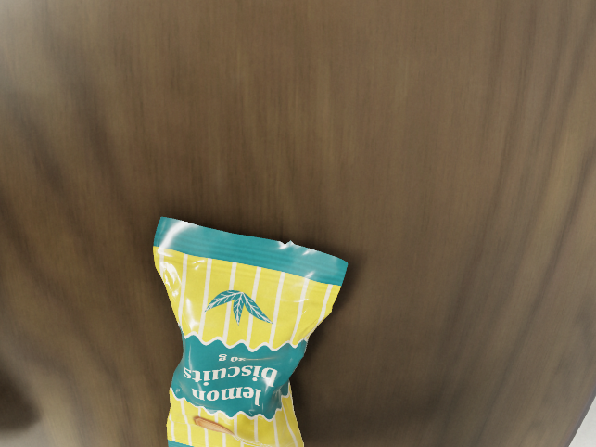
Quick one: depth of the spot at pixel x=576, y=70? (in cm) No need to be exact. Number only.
18

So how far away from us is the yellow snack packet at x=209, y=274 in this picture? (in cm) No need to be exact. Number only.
16

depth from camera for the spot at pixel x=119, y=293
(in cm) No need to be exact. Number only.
17

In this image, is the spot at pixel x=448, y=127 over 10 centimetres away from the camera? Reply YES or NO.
YES

